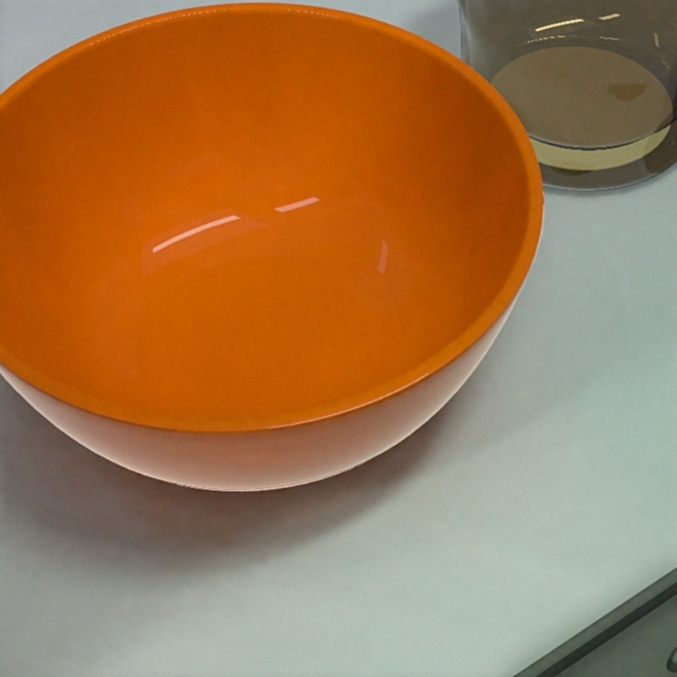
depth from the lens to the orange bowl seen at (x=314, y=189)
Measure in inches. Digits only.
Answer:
13.2
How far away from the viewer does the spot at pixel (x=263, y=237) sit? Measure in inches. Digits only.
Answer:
13.2
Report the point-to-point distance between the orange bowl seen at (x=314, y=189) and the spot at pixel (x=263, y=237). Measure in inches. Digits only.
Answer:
0.6
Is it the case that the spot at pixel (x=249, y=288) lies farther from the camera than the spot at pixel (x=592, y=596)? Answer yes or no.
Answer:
yes
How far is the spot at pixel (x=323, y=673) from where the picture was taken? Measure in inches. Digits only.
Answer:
10.8
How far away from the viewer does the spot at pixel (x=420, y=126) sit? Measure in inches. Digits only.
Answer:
12.5
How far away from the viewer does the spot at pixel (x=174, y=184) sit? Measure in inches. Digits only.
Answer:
13.2
